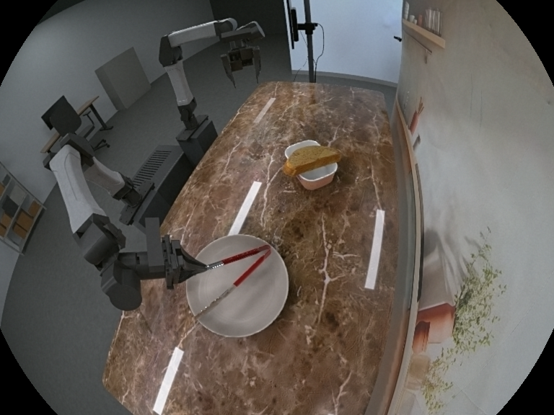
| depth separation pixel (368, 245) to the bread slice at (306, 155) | 8.0 centimetres |
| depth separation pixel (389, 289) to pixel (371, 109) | 40.1 centimetres |
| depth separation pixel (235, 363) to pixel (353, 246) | 12.5 centimetres |
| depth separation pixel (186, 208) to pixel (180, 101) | 10.7 centimetres |
